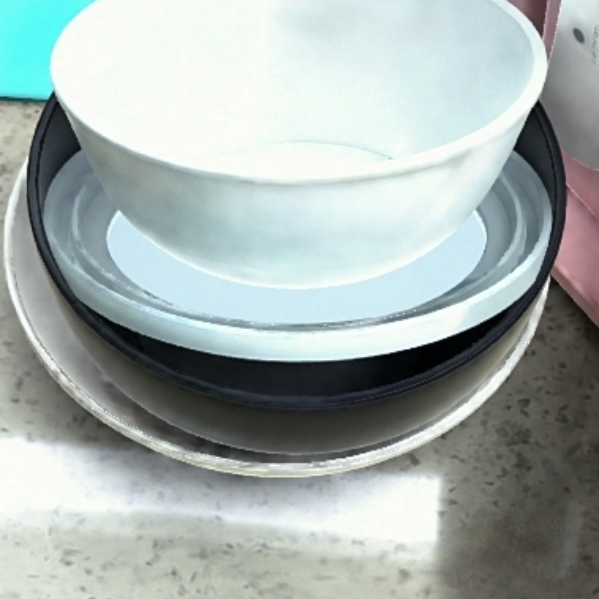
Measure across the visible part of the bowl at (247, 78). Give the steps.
True size ≈ 13.7 cm
Opposite edges: (69, 120), (524, 120)
Apparent size = 524 - 69 = 455 px
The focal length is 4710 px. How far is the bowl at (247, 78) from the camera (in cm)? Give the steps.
Distance = focal length · true size / apparent size = 4710 · 13.7 / 455 = 141.8 cm
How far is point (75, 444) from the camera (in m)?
1.51
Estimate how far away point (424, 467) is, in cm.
150.9
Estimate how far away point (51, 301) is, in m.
1.52
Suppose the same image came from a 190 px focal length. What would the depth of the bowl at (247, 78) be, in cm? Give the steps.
Distance = focal length · true size / apparent size = 190 · 13.7 / 455 = 5.7 cm
